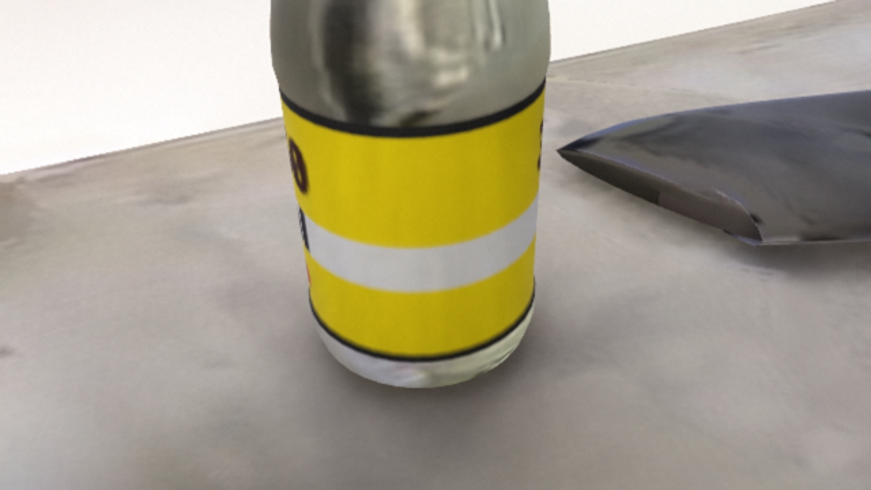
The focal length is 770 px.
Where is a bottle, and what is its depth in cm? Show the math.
Pixel: (392, 286)
Edges: (295, 193), (538, 193)
Span in pixels = 538 - 295 = 243 px
True span ≈ 6.4 cm
Depth = focal length × true span / span in pixels = 770 × 6.4 / 243 = 20.3 cm
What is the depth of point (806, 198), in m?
0.270
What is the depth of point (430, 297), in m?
0.201
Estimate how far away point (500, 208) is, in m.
0.194
